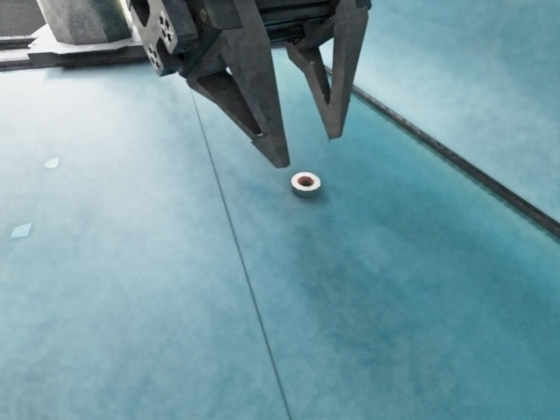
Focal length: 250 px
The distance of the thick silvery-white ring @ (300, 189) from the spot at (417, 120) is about one hundred sixty-seven millimetres.
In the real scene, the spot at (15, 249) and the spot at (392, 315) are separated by two hundred sixty-five millimetres, point to point.
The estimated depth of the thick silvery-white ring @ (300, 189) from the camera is two hundred fourteen millimetres.
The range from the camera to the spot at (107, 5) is four hundred twenty-four millimetres.
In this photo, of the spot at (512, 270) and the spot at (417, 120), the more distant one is the spot at (417, 120).
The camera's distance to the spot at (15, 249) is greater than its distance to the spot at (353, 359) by forty-seven millimetres.
